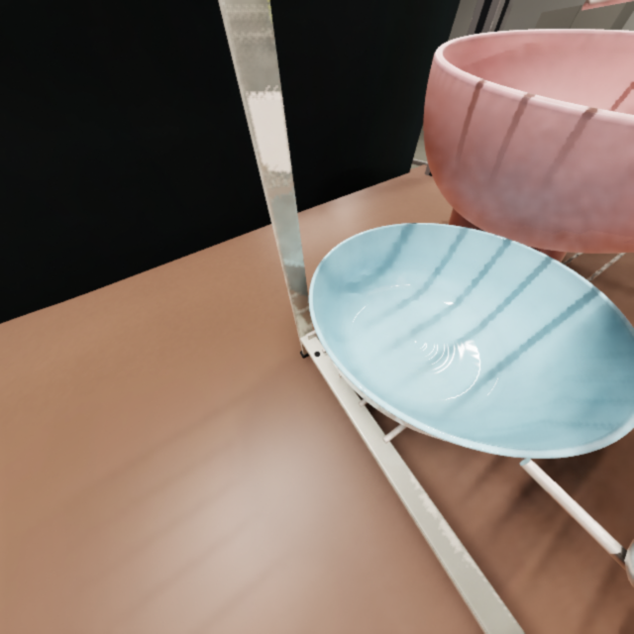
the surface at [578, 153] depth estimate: 7.0 cm
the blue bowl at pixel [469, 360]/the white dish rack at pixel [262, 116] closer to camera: The white dish rack
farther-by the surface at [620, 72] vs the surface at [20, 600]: 5.1 cm
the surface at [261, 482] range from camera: 11.2 cm
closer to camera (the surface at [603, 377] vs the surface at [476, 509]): The surface at [603, 377]
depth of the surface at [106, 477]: 11.8 cm
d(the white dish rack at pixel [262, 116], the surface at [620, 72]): 28.2 cm
